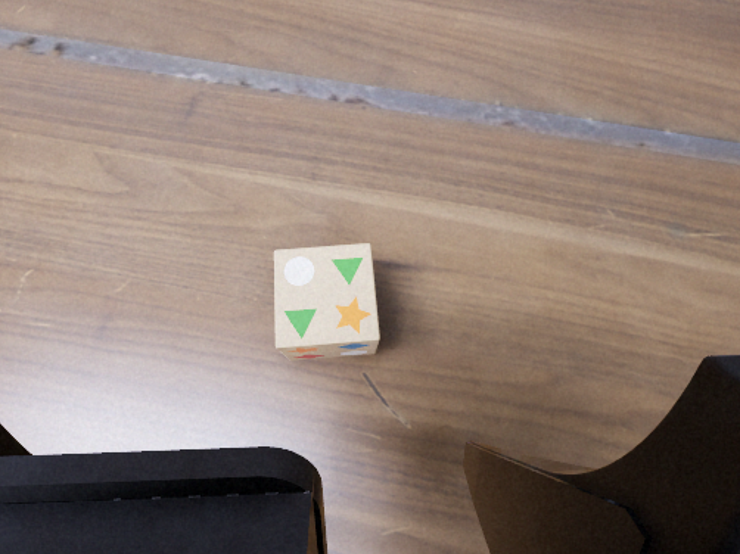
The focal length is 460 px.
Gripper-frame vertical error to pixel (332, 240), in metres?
0.012 meters up

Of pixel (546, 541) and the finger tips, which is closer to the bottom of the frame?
Pixel (546, 541)

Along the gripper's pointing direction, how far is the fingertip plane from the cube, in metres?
0.080 meters

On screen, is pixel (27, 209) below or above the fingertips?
Above

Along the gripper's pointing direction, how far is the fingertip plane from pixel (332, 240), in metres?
0.150 meters

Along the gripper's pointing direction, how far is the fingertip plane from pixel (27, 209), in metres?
0.169 meters

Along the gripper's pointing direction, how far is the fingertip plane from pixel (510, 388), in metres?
0.085 meters

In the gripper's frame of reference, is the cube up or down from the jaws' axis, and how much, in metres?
0.012 meters up

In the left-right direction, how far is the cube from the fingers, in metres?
0.012 meters left

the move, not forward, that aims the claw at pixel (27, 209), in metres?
0.204 meters left / 0.027 meters up

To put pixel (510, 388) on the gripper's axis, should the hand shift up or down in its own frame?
Down

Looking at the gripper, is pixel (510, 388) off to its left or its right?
Right

